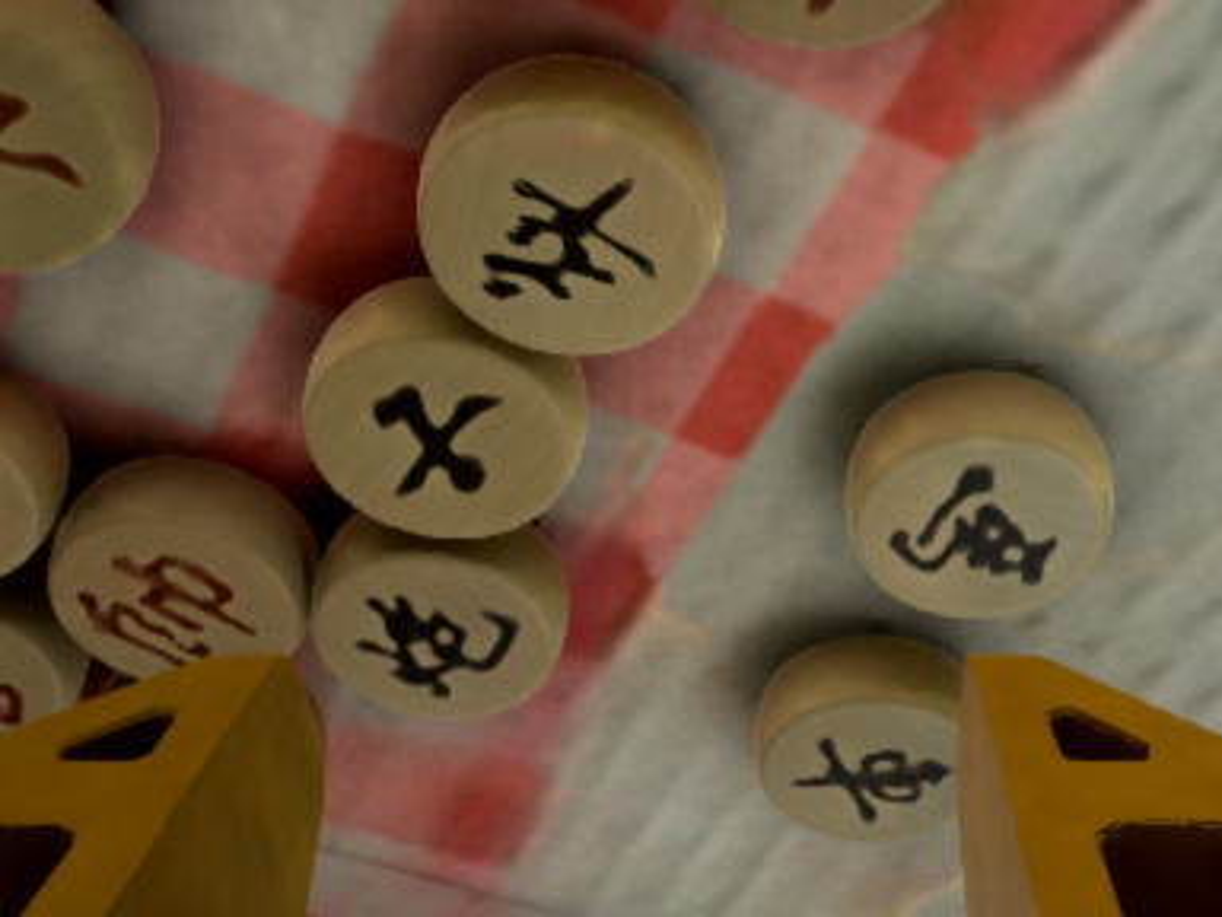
The estimated width of the black horse at pixel (x=994, y=539) is 2.6 centimeters.
The estimated width of the black soldier at pixel (x=548, y=176) is 2.6 centimeters.
From the lens, the black soldier at pixel (x=548, y=176) is about 15.2 centimeters away.
A string stretched from the black horse at pixel (x=994, y=539) to the black advisor at pixel (x=380, y=399) would measure 6.0 centimeters.
